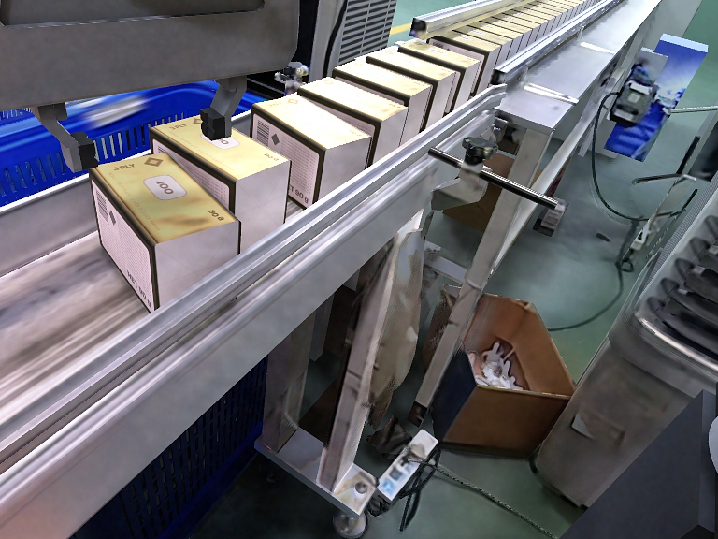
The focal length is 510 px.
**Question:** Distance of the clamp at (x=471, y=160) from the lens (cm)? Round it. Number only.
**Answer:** 63

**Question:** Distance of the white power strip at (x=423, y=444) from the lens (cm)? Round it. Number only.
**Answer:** 135

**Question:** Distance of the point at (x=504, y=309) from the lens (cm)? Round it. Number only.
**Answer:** 156

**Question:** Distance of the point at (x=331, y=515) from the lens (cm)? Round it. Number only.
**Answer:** 119

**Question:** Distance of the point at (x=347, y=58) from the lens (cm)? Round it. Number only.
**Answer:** 121

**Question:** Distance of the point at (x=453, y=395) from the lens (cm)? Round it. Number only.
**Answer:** 135

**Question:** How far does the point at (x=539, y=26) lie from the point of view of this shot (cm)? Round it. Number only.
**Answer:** 114

